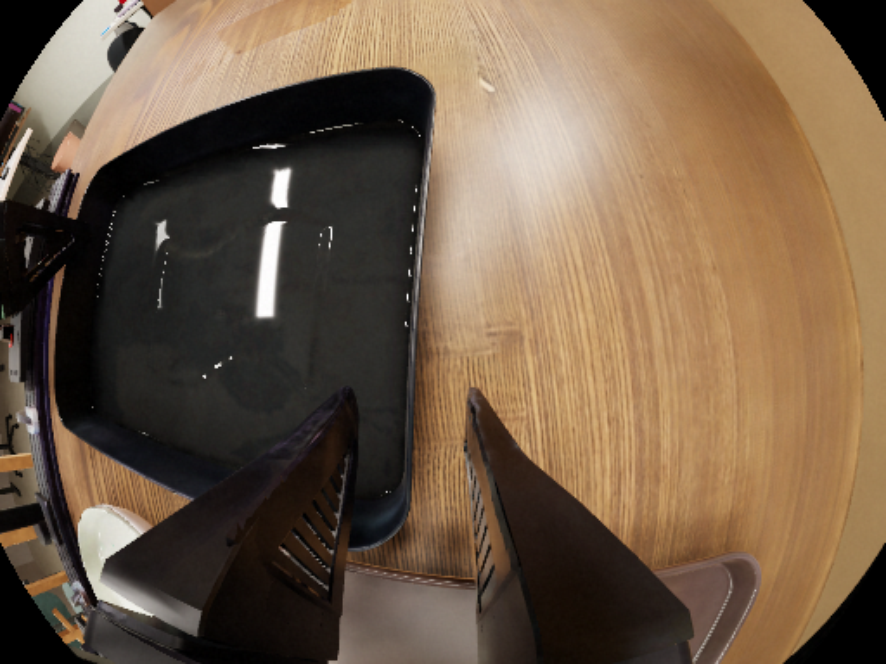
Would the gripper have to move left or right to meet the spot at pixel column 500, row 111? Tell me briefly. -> Pretty sure it's right.
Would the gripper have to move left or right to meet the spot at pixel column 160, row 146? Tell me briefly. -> Pretty sure it's left.
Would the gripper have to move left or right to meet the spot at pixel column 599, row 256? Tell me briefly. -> Pretty sure it's right.
